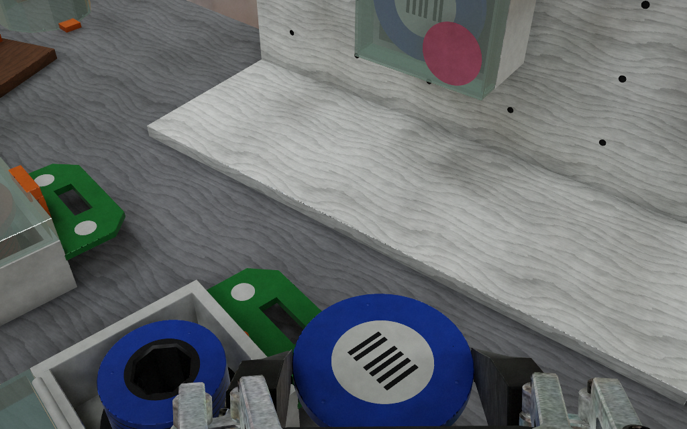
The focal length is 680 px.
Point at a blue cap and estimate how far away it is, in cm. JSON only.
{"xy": [355, 379], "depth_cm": 21.8}
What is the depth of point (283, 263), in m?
0.359
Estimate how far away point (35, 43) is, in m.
0.547
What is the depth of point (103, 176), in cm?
41.5
